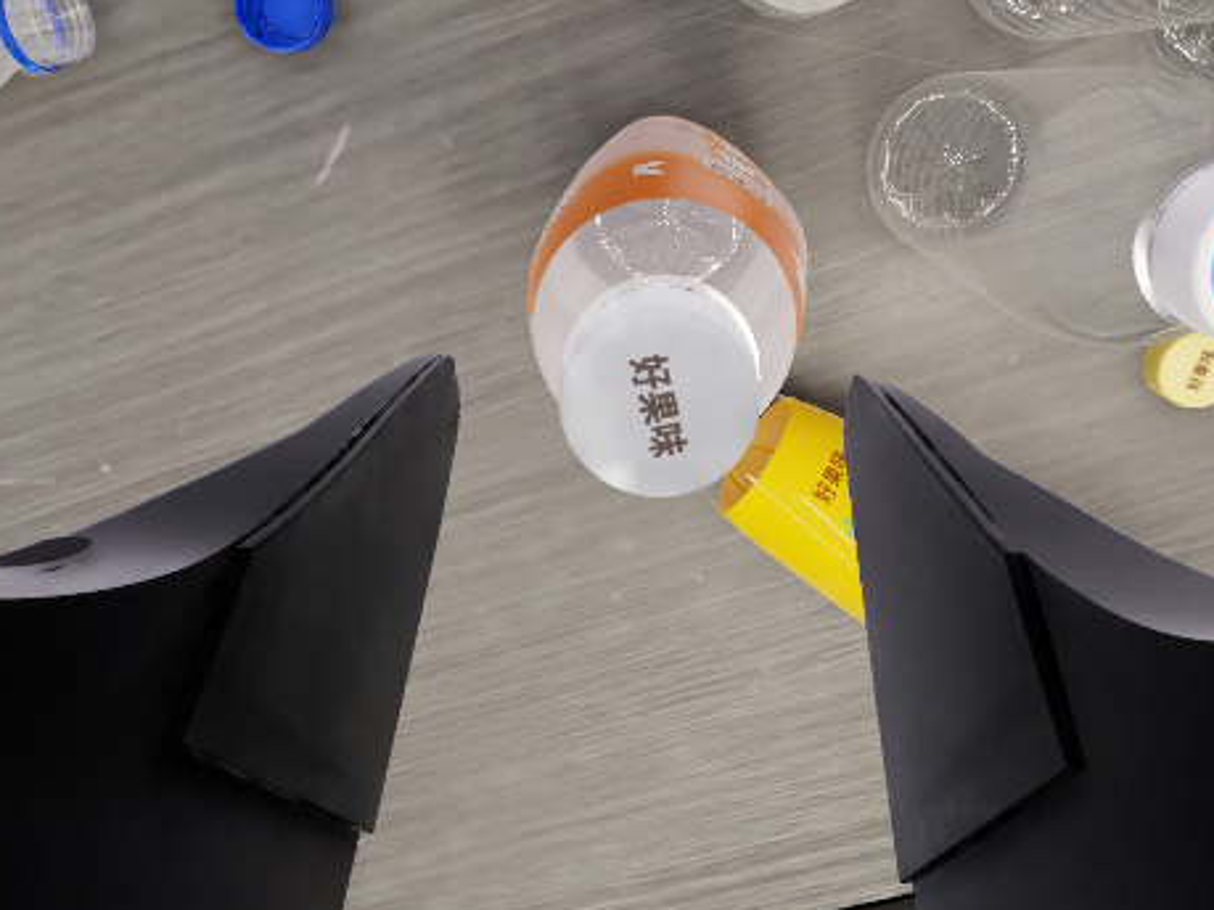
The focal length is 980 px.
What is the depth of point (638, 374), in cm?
14.3
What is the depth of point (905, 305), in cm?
36.4
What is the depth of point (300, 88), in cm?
35.0
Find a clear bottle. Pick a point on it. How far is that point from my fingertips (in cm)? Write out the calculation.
Where the fingertips would meet: at (650, 351), depth ~ 14.1 cm
Clear bottle: at (1098, 183), depth ~ 18.5 cm
Ahead = object depth - fingertip depth = 18.5 - 14.1 = 4.4 cm
Right of the fingertips ~ 8.4 cm
Down from the fingertips ~ -3.2 cm
Distance = sqrt(ahead**2 + right**2 + down**2) = sqrt(4.4**2 + 8.4**2 + (-3.2)**2) = 10.0 cm
